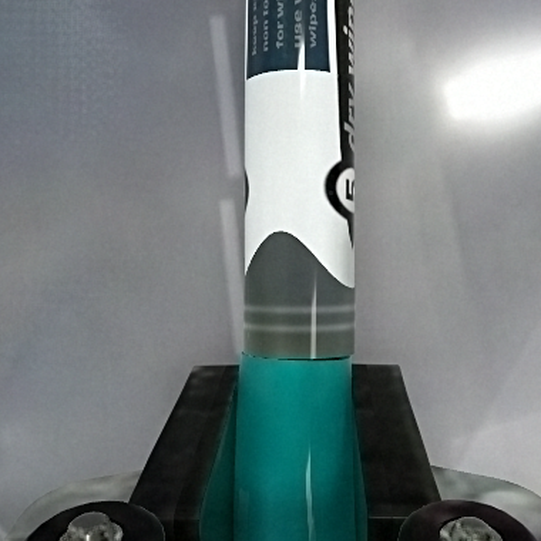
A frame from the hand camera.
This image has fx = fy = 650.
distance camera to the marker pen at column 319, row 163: 8.7 cm
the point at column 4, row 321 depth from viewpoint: 11.7 cm
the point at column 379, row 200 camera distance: 11.1 cm
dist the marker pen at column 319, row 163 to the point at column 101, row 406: 6.0 cm
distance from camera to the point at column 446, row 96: 10.9 cm
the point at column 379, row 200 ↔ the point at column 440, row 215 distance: 1.1 cm
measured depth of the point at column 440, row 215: 11.0 cm
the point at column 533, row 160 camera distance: 10.7 cm
